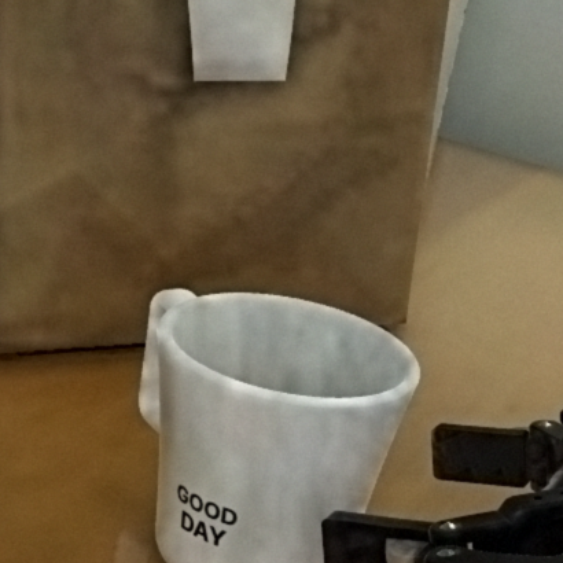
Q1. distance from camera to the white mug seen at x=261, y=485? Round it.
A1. Relative to the camera, the white mug seen at x=261, y=485 sits at a depth of 40 cm.

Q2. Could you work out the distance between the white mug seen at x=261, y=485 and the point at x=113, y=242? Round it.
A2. Taking depth into account, the white mug seen at x=261, y=485 and the point at x=113, y=242 are 22 cm apart.

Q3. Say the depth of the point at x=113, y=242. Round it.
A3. From the viewpoint of this photo, the point at x=113, y=242 is 59 cm away.

